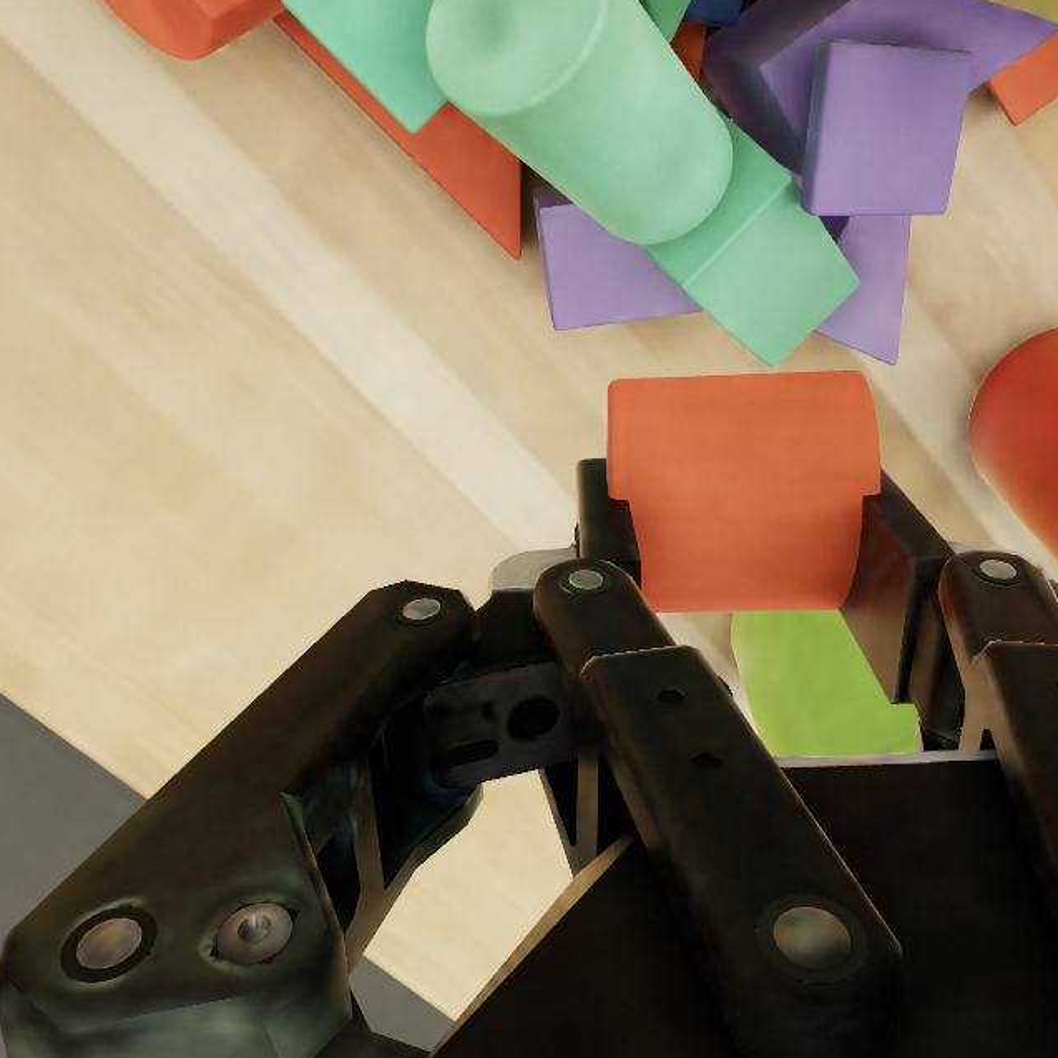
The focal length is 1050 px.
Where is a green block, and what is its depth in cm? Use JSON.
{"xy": [625, 105], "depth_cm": 19.6}
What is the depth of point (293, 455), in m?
0.349
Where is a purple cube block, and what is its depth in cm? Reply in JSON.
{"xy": [866, 146], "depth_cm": 23.2}
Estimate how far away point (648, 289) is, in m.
0.299
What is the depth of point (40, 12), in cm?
29.1
